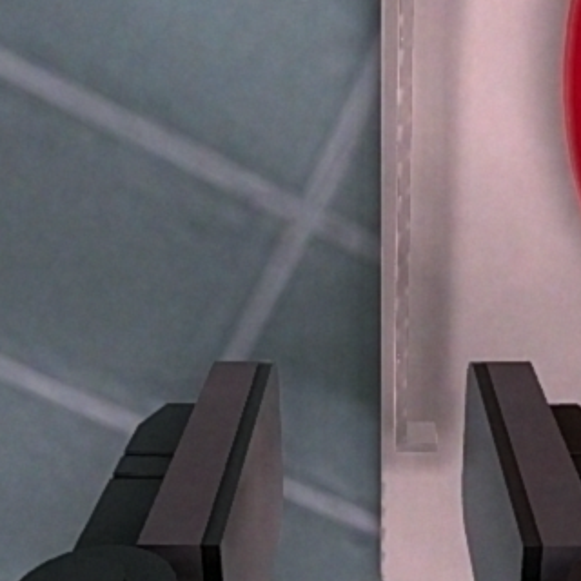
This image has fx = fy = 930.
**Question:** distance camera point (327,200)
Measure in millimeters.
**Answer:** Maybe 121 millimeters.

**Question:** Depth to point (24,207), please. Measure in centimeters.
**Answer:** About 13 centimeters.

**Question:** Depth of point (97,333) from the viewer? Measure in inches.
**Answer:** 5 inches from the camera.

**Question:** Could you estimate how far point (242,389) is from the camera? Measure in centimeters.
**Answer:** Around 10 centimeters.

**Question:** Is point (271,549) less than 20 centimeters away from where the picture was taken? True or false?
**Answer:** True

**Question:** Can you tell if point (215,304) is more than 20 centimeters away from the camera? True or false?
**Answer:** False

